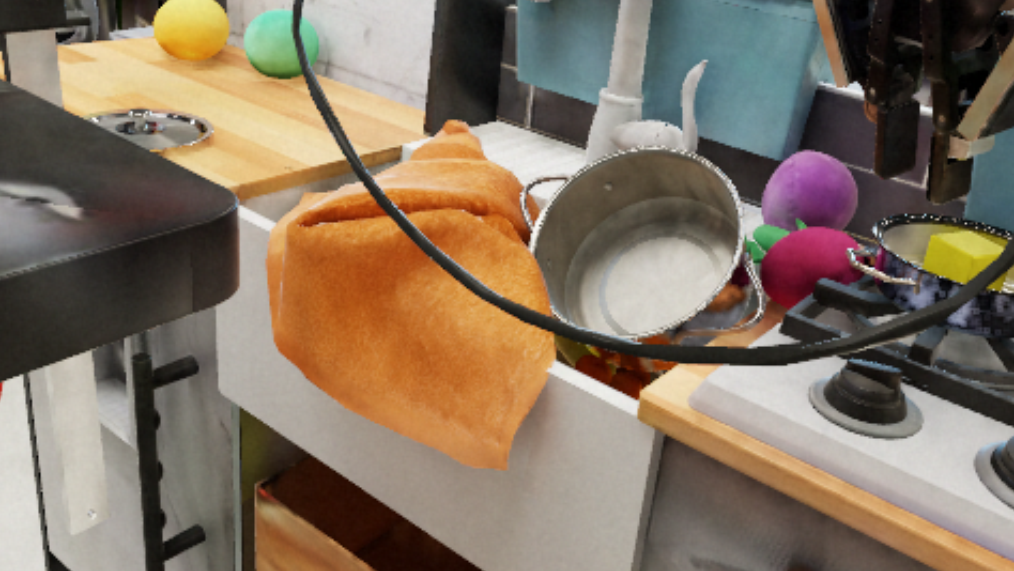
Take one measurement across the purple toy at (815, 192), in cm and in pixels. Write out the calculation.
True size: about 5.9 cm
Opposite edges: (763, 192), (857, 192)
Size in the image = 857 - 763 = 94 px
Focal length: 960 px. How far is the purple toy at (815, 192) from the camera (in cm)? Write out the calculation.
Distance = focal length * true size / size in the image = 960 * 5.9 / 94 = 60.3 cm
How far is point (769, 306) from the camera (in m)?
0.554
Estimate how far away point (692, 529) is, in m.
0.465
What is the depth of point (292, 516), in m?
0.685
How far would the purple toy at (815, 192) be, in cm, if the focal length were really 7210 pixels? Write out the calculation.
Distance = focal length * true size / size in the image = 7210 * 5.9 / 94 = 452.5 cm
